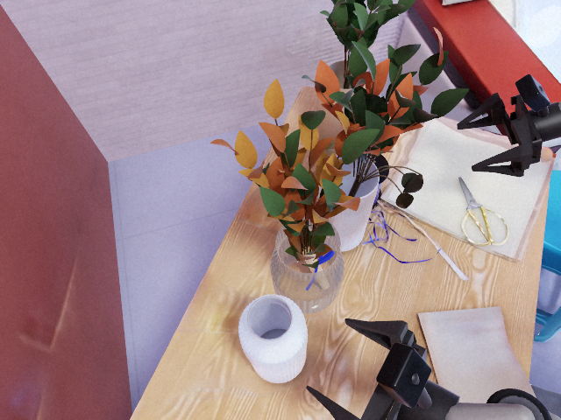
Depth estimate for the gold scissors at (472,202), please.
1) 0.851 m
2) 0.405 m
1
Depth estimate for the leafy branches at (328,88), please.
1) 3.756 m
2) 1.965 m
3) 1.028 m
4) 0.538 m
4
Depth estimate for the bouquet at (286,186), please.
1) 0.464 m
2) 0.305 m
1
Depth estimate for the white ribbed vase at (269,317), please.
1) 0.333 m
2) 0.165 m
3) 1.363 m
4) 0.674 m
4
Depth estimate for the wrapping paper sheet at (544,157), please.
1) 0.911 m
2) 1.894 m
1
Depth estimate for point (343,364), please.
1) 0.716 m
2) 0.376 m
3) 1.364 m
1
